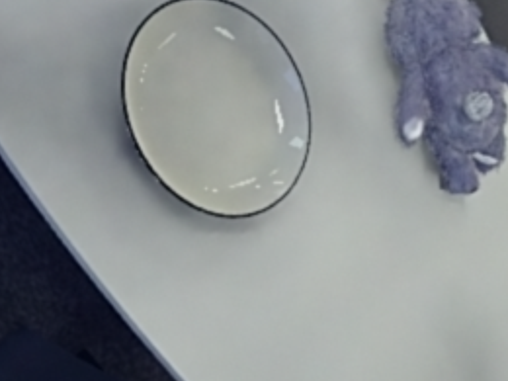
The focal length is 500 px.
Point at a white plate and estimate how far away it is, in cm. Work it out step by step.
Position in the image: (215, 149)
Opposite edges: (164, 4), (267, 209)
Apparent span = √((267 - 164)² + (209 - 4)²) = 229 px
True span ≈ 18.1 cm
Depth = focal length · true span / apparent span = 500 · 18.1 / 229 = 39.5 cm
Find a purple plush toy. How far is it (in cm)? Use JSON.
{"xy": [428, 26], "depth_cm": 51.1}
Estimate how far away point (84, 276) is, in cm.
107.8
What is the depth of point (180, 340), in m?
0.356
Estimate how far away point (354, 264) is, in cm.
47.4
